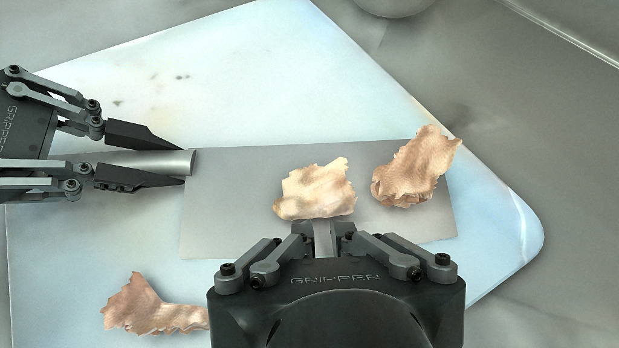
How far is the spot at <35, 119> to the spot at <54, 117>? Use m. Digits only. 0.015
How far is the spot at <554, 268> from the spot at <431, 179>? Use m. Digits only. 0.116
what depth is the spot at <54, 117> at
Use m. Digits only. 0.233
What is the distance between the camera and the spot at <35, 119>? Use m. Digits only. 0.219
